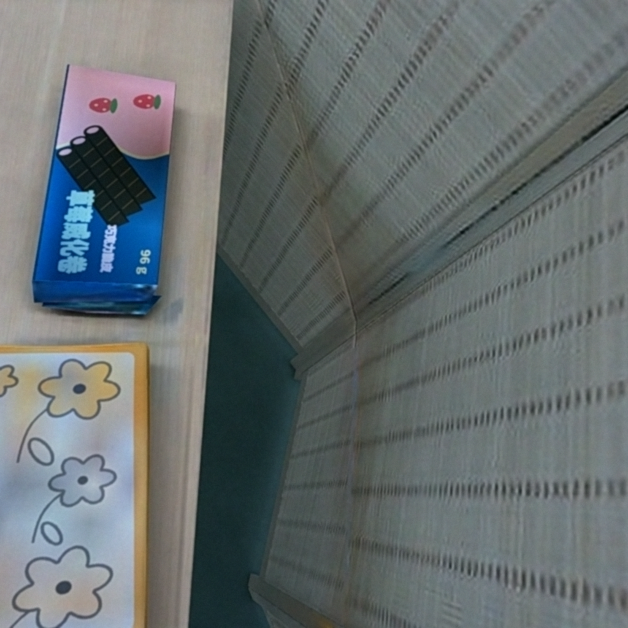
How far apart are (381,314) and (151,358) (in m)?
0.46

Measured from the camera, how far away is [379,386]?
2.576 feet

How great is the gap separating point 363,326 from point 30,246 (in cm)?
55.8

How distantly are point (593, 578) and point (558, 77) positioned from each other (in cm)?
39.4

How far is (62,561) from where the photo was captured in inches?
13.88

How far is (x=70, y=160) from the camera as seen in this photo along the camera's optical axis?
469 millimetres

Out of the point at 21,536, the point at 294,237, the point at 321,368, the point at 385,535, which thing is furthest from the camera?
the point at 321,368

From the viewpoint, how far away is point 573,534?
376 millimetres

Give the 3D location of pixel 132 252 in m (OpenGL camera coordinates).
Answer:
(-0.151, 0.051, -0.460)

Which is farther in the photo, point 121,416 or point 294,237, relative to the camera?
point 294,237

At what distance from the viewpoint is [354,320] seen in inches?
38.21

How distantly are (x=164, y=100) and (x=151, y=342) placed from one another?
0.22 meters

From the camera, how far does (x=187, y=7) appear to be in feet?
1.99

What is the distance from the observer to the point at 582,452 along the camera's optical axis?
39.0 cm

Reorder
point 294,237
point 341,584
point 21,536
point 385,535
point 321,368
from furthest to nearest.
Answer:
point 321,368, point 294,237, point 341,584, point 385,535, point 21,536

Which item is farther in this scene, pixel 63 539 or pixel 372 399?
pixel 372 399

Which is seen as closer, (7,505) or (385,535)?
(7,505)

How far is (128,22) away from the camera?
1.897 feet

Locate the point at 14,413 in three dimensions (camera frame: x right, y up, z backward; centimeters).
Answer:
(-20.0, -6.6, -37.0)

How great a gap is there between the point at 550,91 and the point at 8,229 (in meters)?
0.49

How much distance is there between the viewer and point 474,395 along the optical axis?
544 mm

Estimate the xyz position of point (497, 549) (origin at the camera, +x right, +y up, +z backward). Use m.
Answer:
(0.148, -0.189, -0.444)

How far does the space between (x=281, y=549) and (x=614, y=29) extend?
0.92 meters
